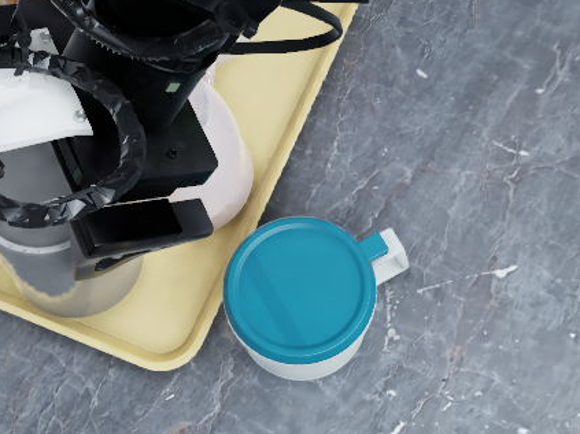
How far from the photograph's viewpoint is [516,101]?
665mm

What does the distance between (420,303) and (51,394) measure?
23.7 cm

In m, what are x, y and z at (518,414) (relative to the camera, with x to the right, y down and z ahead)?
(0.143, 0.123, 0.597)

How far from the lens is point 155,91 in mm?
424

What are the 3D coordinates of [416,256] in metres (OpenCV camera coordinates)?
(0.082, 0.026, 0.632)

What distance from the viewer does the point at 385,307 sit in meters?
0.62

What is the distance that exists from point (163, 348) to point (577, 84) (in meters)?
0.33

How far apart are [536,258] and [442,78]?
142 mm

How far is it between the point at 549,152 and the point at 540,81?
5.4cm

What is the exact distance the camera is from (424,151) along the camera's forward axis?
656mm

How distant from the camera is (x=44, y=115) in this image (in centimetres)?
42.8

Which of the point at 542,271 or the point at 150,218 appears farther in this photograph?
the point at 542,271

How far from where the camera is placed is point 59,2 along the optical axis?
0.38 metres

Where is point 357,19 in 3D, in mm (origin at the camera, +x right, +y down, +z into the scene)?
(48, -139, 690)

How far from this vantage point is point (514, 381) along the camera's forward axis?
60.3cm

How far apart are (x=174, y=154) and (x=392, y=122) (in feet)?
0.81

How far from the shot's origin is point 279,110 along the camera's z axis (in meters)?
0.67

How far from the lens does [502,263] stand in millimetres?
629

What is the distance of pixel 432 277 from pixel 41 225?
319 millimetres
